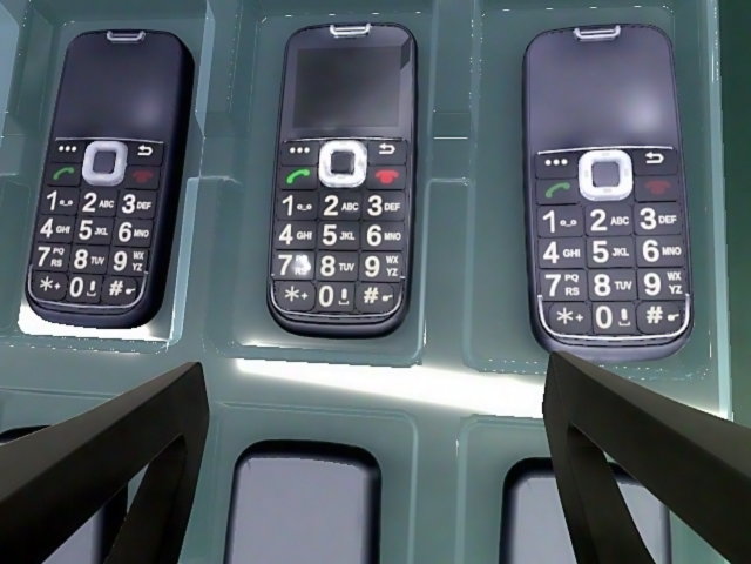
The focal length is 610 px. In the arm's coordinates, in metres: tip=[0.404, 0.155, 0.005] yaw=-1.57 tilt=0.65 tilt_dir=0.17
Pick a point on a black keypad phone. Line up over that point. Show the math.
Black keypad phone: pixel (322, 212)
Spot straight below the gripper: (409, 384)
Gap right in the picture ≈ -0.031 m
Gap up in the picture ≈ 0.061 m
Picture right, in the arm's axes = (cos(yaw), sin(yaw)) = (cos(-1.57), sin(-1.57)) = (0.001, -1.000)
Picture up, in the arm's axes = (-sin(yaw), cos(yaw)) = (1.000, 0.001)
Move = gap right · picture right + gap up · picture up = -0.031 · (0.001, -1.000) + 0.061 · (1.000, 0.001) = (0.061, 0.031) m
Target = tip + move = (0.404, 0.155) + (0.061, 0.031) = (0.465, 0.186) m
Distance to move = √(0.061² + 0.031²) = 0.068 m
Lined up before moving (within 0.02 m)? 0.068 ≥ 0.02, so no
